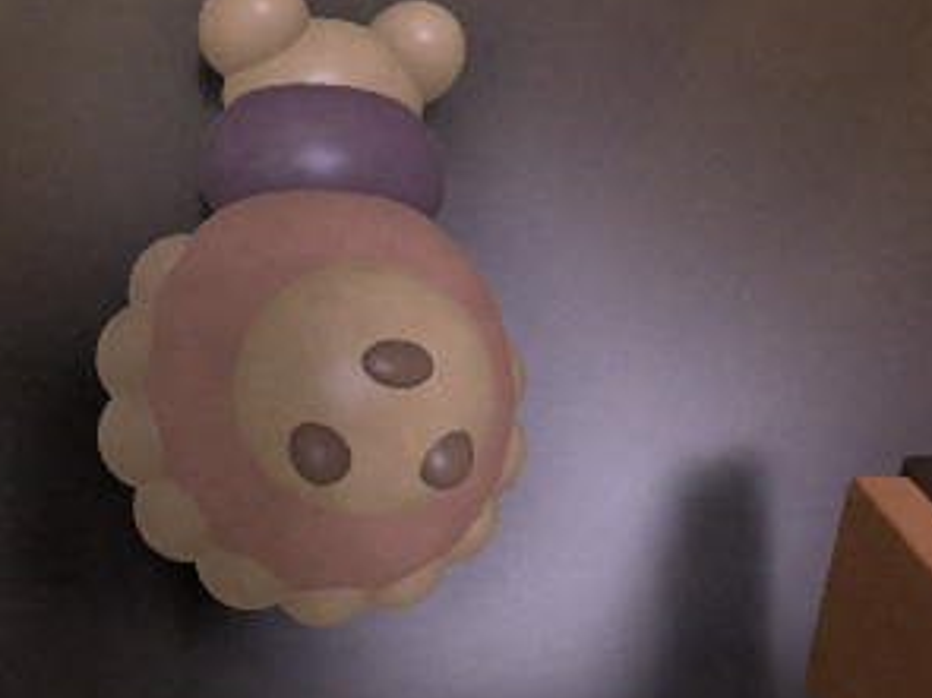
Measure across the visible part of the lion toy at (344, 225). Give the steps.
True size ~ 4.0 cm
Opposite edges: (273, 606), (385, 10)
Apparent size = sqrt((385 - 273)**2 + (606 - 10)**2) = 606 px
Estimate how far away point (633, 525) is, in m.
0.10
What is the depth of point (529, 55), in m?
0.10
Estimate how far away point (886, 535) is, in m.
0.07
